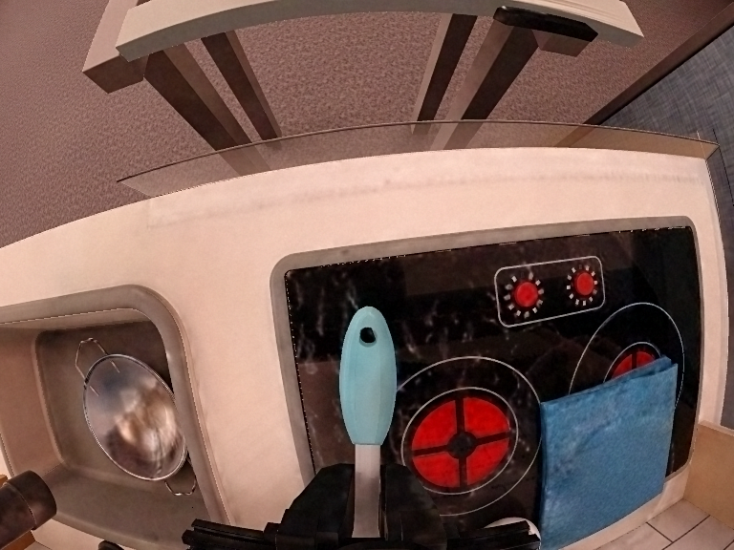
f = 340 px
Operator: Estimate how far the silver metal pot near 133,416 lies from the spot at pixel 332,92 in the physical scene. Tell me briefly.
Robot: approx 86.6 cm
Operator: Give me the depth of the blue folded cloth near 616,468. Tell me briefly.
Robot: The camera is 14.5 cm from the blue folded cloth near 616,468.
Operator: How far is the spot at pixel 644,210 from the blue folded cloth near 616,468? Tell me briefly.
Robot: Straight line: 16.1 cm.
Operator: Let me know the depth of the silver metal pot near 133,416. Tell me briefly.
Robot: Close to 21.3 cm.
